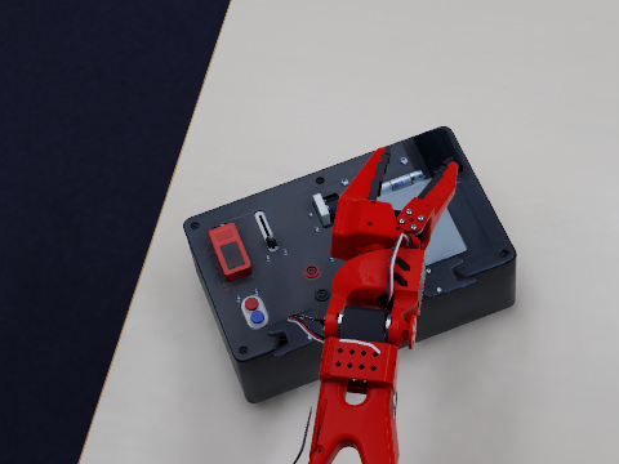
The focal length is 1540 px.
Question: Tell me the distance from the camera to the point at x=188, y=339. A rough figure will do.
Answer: 5 ft

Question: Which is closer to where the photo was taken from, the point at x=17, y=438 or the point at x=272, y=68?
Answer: the point at x=272, y=68

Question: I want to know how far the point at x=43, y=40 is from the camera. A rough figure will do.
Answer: 8 ft

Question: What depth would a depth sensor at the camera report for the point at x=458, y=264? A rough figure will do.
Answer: 4 ft

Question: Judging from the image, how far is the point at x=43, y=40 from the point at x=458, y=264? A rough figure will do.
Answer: 5 ft

